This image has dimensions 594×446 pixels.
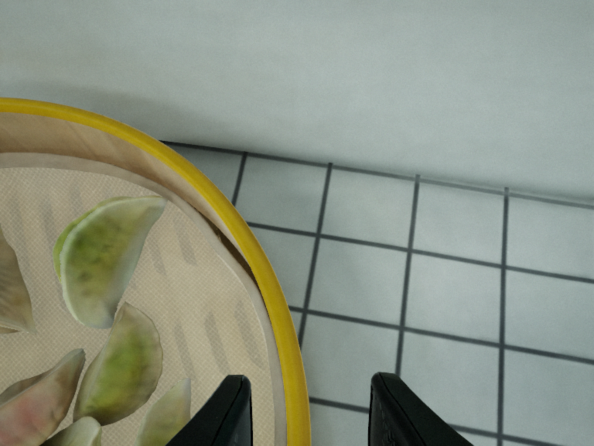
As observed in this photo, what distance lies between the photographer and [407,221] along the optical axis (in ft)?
0.800

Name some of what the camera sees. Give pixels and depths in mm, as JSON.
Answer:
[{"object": "small green dumpling", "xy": [113, 379], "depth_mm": 176}]

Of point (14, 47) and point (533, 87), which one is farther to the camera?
point (14, 47)

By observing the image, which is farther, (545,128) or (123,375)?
(545,128)

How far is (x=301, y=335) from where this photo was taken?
0.225m

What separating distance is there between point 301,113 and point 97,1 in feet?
0.305

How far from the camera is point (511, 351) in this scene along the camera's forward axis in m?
0.221

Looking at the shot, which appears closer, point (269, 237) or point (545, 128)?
point (545, 128)

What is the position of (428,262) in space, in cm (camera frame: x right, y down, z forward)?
(6.6, 2.0, 23.7)

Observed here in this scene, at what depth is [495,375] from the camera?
0.713 ft

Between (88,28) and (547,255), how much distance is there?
0.236 meters

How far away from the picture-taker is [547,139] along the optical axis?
0.206 m

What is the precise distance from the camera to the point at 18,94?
24.4 centimetres

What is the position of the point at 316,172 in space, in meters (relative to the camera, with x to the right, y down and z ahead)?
(0.011, -0.027, 0.254)

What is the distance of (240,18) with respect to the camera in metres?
0.170

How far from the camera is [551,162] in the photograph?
0.729 ft

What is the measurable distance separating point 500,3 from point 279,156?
0.450 ft

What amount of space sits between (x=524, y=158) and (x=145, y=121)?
0.624ft
